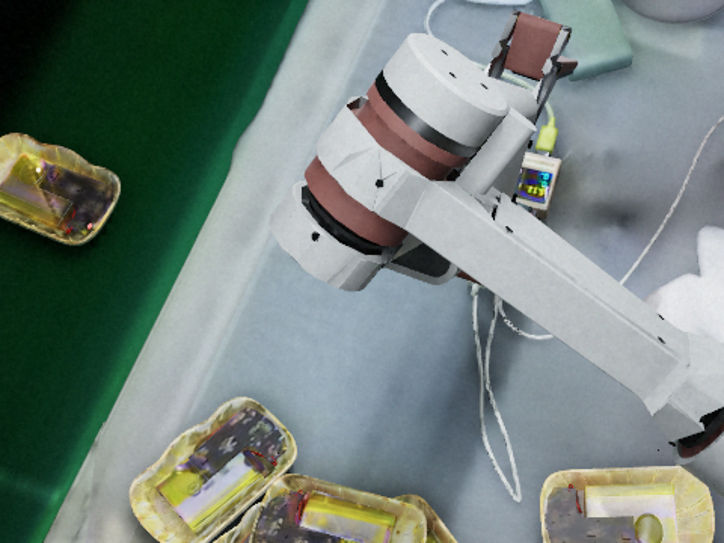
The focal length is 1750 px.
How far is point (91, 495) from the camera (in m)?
1.03
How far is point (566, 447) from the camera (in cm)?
103.2
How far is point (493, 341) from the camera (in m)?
1.07
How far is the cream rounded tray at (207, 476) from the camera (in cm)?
100.9
